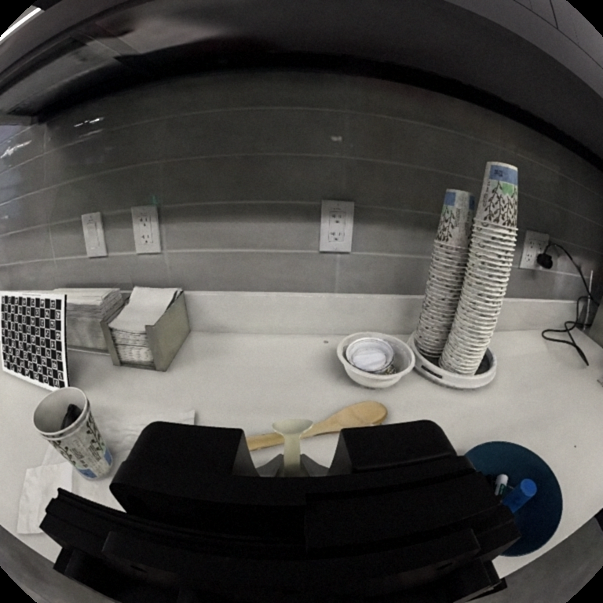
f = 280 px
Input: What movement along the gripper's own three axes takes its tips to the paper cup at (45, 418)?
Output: Left 335 mm, down 94 mm, forward 82 mm
